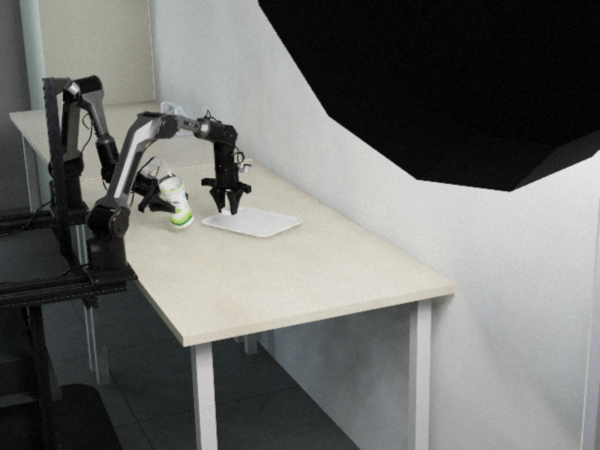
Q1. For pixel (192, 74) and the clear bottle at pixel (176, 193), whose distance to the camera is larger?
A1. pixel (192, 74)

Q2. what is distance of pixel (86, 406) to the camera
In feet, please. Roughly is fine.
A2. 10 feet

Q3. how far away is the white tray at pixel (247, 222) from the camera in this shot
In feet, please. Roughly is fine.
A3. 9 feet

Q4. Seen from the camera, which is farther off, pixel (338, 55) or pixel (165, 271)?
A4. pixel (165, 271)

